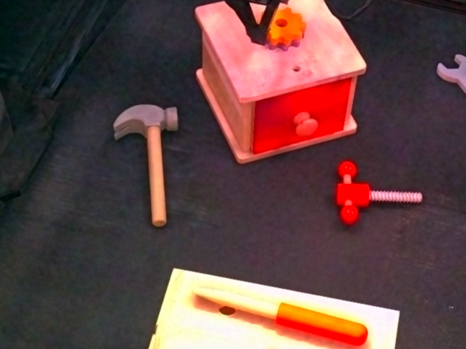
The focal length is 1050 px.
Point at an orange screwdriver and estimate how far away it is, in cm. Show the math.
Pixel: (333, 327)
Edge pixels: (192, 289), (367, 337)
Apparent size = √((367 − 192)² + (337 − 289)²) = 181 px
Actual size ≈ 15.7 cm
Distance = focal length × actual size / apparent size = 1050 × 15.7 / 181 = 91.1 cm
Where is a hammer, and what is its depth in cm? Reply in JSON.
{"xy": [148, 117], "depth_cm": 118.4}
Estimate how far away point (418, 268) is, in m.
1.117
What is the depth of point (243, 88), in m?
1.111
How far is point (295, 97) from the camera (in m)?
1.138
